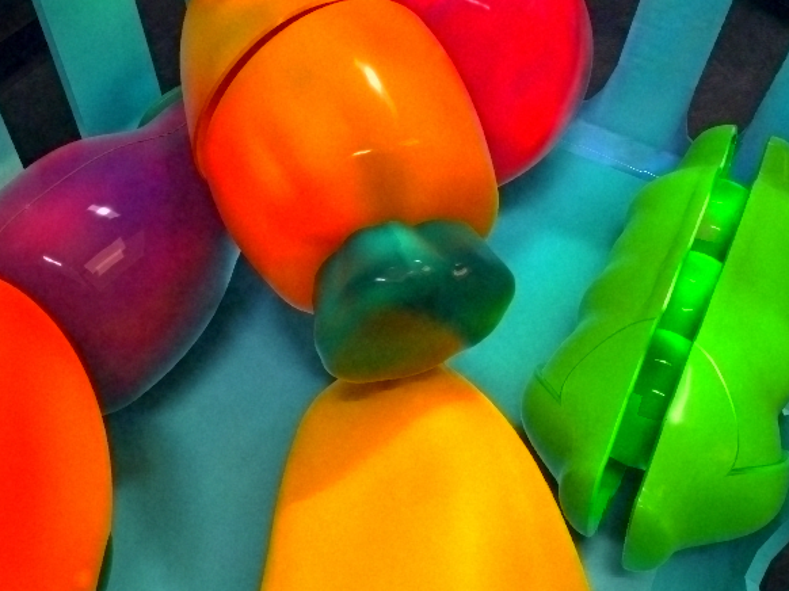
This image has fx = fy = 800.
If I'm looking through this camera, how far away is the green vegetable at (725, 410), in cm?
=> I'd estimate 10.0 centimeters.
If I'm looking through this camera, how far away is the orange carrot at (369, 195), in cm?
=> I'd estimate 8.7 centimeters.
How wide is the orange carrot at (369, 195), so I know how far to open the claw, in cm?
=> About 3.2 centimeters, judging by the image.
